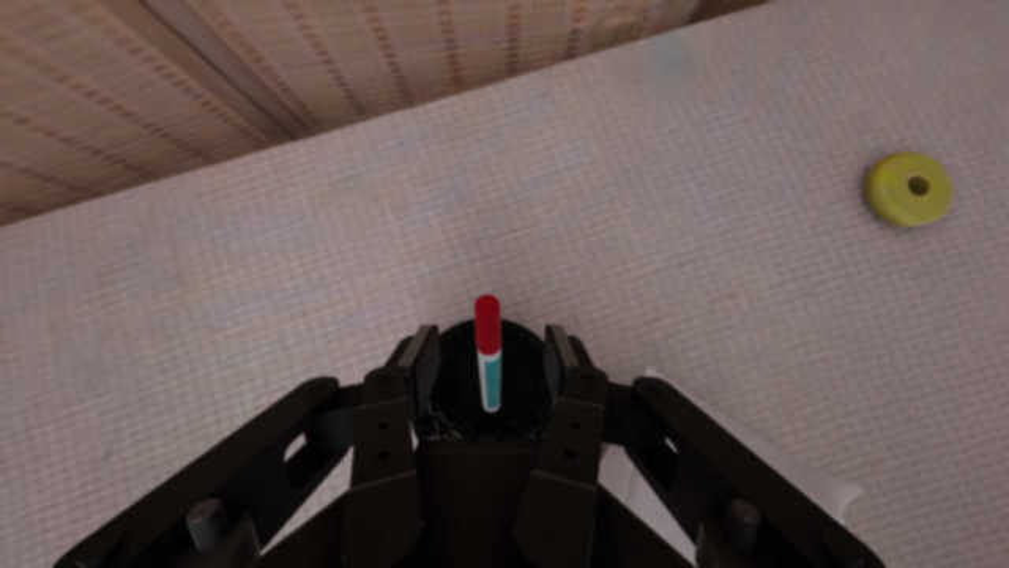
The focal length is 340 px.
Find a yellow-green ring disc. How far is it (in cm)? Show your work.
Position in the image: (901, 188)
Edge pixels: (908, 151), (908, 226)
Apparent size = 226 - 151 = 75 px
Physical size ~ 6.7 cm
Distance from the camera = focal length * physical size / apparent size = 340 * 6.7 / 75 = 30.4 cm
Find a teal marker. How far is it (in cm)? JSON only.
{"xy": [489, 385], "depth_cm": 22.8}
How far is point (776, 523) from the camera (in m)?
0.061
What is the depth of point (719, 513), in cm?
7.0
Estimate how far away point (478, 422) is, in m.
0.278
